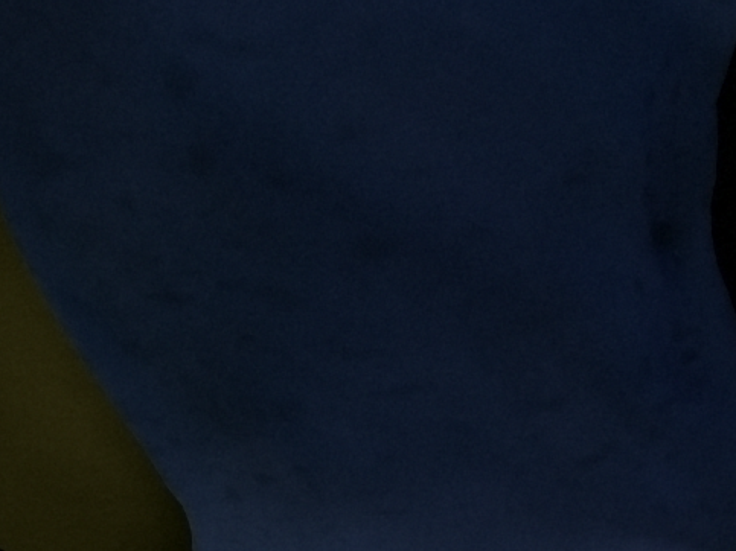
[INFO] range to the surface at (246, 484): 11 cm
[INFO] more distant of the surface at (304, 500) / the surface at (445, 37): The surface at (304, 500)
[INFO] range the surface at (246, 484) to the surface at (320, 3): 5 cm
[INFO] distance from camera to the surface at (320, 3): 8 cm
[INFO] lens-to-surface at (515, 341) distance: 9 cm
